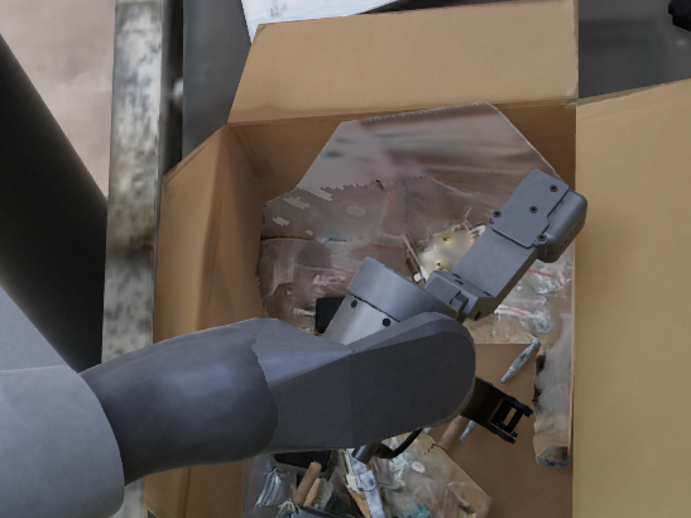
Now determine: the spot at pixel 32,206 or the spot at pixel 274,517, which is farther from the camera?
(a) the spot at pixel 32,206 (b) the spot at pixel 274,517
a
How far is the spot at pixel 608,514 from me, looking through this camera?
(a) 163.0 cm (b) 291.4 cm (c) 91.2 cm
c
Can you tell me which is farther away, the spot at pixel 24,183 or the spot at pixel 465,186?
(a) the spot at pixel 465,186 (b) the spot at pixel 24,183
b
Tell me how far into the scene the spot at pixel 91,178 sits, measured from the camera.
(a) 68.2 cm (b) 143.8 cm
b
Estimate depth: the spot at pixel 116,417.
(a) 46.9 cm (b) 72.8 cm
b
